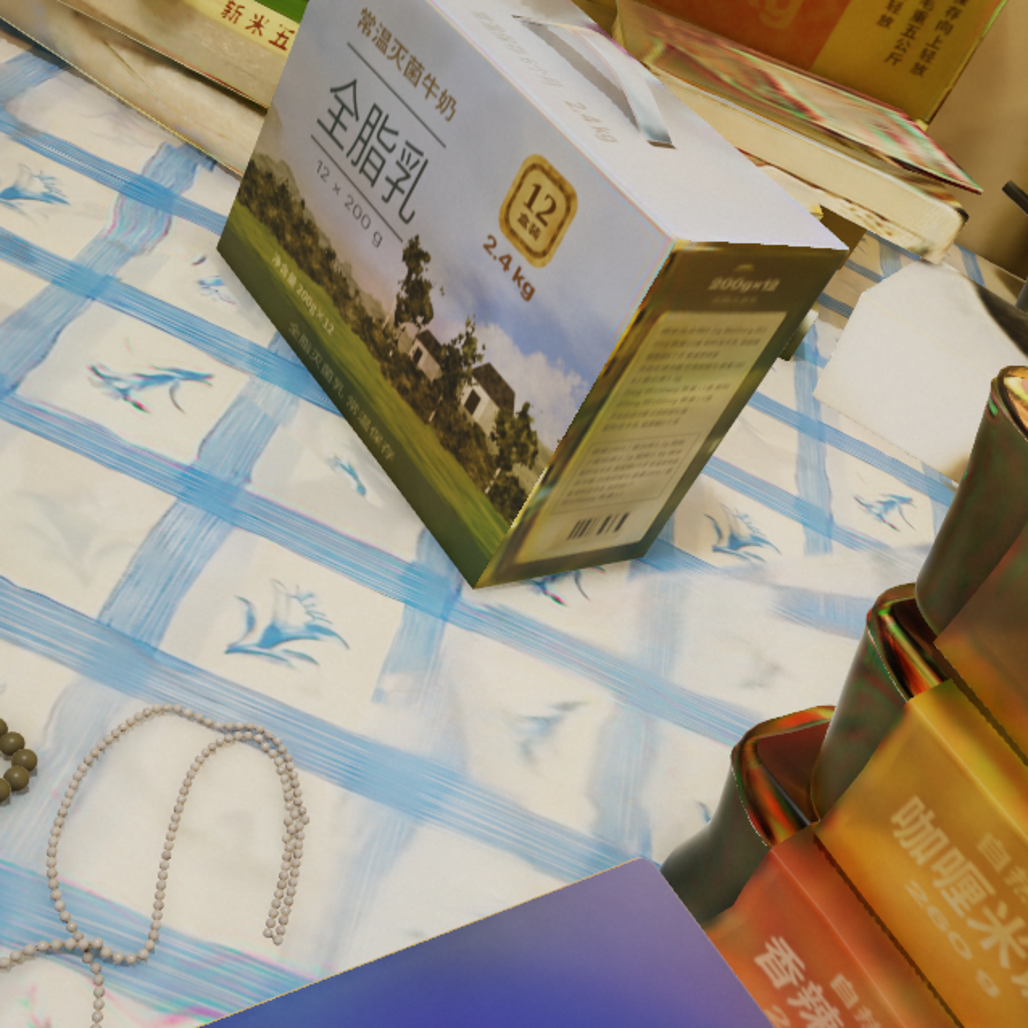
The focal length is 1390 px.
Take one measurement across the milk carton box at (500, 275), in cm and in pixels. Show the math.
Actual span ≈ 30.2 cm
Endpoints: (279, 79), (708, 460)
Span in pixels = √((708 - 279)² + (460 - 79)²) = 574 px
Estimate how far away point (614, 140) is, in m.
0.617
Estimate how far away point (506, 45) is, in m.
0.649
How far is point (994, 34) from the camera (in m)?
1.386
